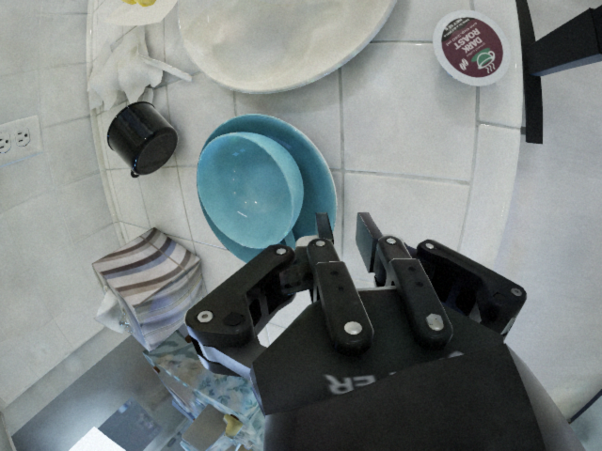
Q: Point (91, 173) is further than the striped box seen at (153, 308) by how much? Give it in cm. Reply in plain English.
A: 9.8 centimetres farther.
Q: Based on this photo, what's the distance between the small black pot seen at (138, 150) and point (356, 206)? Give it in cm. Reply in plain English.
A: Somewhere around 23.5 centimetres.
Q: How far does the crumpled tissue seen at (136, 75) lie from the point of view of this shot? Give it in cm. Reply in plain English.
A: Maybe 26.7 centimetres.
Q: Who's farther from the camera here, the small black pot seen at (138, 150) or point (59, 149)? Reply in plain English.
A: The more distant is point (59, 149).
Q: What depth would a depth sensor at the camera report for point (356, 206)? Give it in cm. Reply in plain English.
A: Depth: 23.7 centimetres.
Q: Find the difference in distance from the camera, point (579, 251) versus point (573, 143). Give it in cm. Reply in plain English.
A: Point (579, 251) is 11.7 centimetres farther back.
